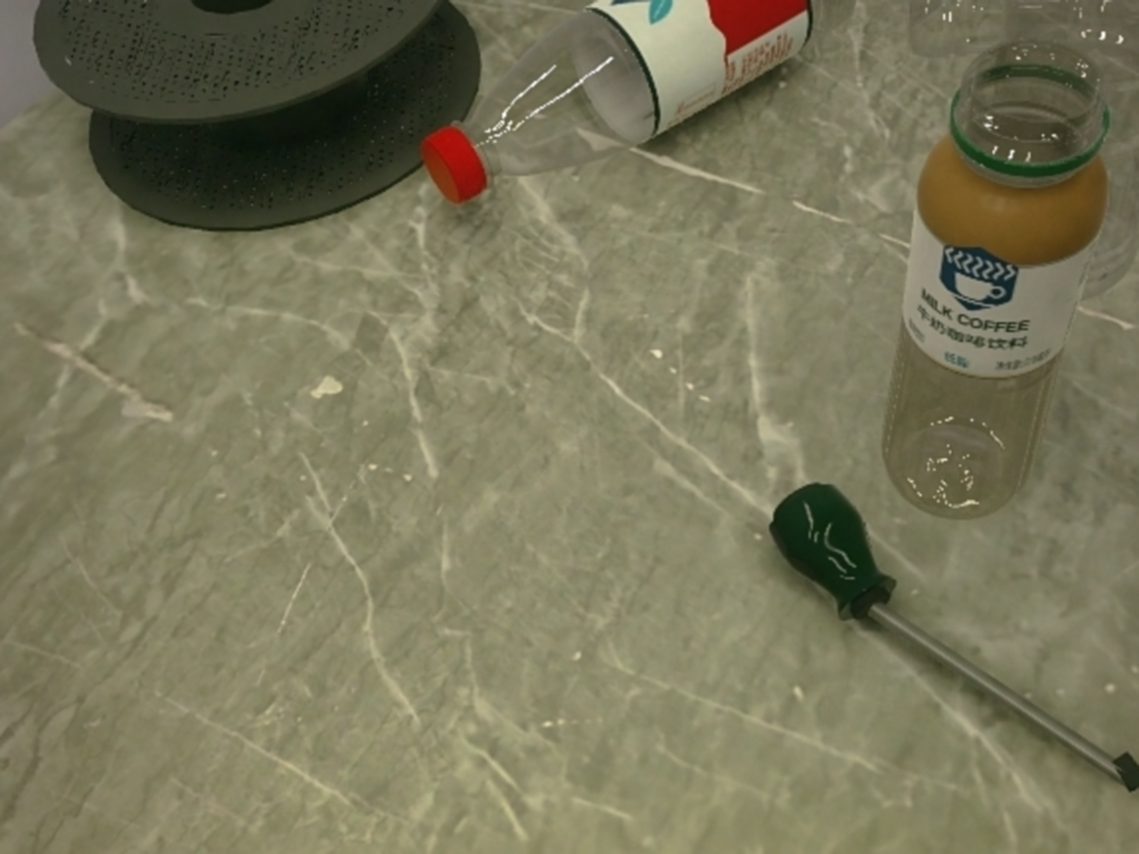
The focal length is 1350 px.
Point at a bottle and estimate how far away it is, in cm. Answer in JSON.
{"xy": [997, 269], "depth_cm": 37.1}
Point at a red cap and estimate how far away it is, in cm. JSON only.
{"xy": [438, 159], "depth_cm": 56.8}
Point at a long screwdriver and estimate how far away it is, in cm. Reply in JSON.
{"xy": [817, 514], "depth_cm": 45.0}
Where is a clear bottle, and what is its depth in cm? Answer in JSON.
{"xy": [653, 50], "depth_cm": 57.5}
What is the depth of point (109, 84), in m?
0.587
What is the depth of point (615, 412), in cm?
52.6
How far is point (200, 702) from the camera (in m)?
0.470
